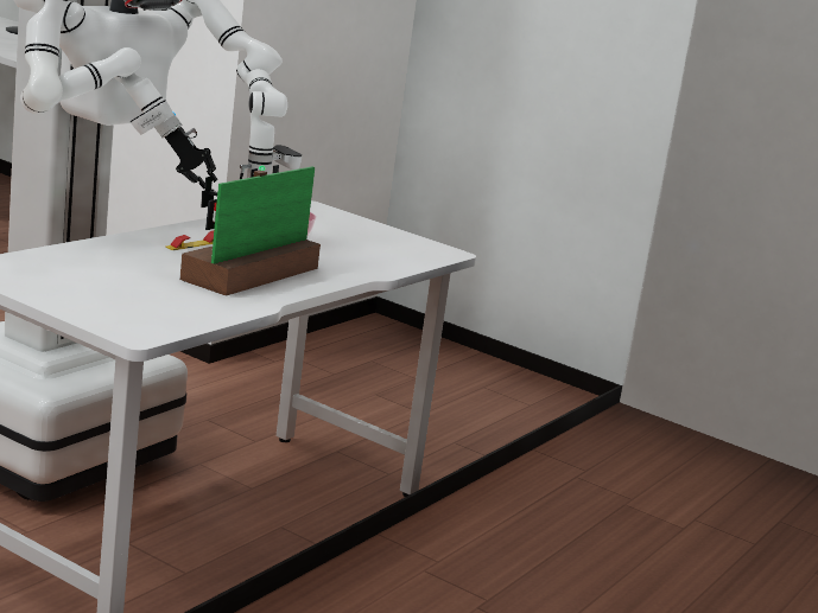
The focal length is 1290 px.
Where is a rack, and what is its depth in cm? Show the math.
Position in the image: (261, 219)
Endpoints: (243, 179), (252, 287)
Apparent size = √((252 - 243)² + (287 - 179)²) = 108 px
Real size ≈ 25.3 cm
Depth = focal length × real size / apparent size = 1290 × 25.3 / 108 = 302.2 cm
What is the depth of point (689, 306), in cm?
449.7
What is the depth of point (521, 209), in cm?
475.8
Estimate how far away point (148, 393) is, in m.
3.471
